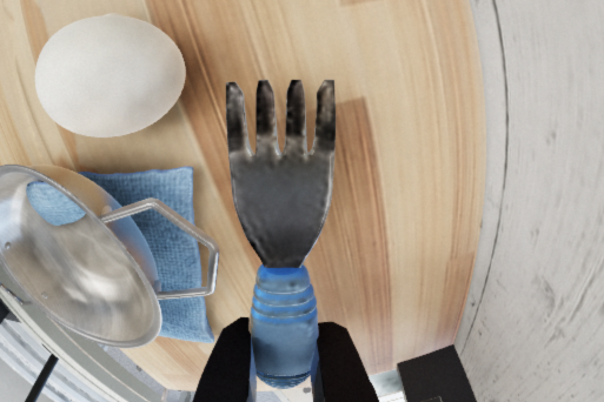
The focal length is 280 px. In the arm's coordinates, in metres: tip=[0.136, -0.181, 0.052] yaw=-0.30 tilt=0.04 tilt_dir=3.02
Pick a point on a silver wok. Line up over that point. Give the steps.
Silver wok: pixel (97, 269)
Spot straight below the gripper: (284, 280)
Gap right in the image ~ -0.096 m
Gap up in the image ~ 0.001 m
Image right, in the arm's axes = (cos(yaw), sin(yaw)) = (cos(-0.30), sin(-0.30)) = (0.955, -0.296)
Image up, in the arm's axes = (-sin(yaw), cos(yaw)) = (0.296, 0.955)
Move = gap right * image right + gap up * image up = -0.096 * (0.955, -0.296) + 0.001 * (0.296, 0.955) = (-0.091, 0.029) m
New position = tip + move = (0.136, -0.181) + (-0.091, 0.029) = (0.045, -0.152) m
Distance to move = sqrt((-0.091)**2 + 0.029**2) = 0.096 m
Lined up before the move (within 0.02 m)? 0.096 >= 0.02, so no
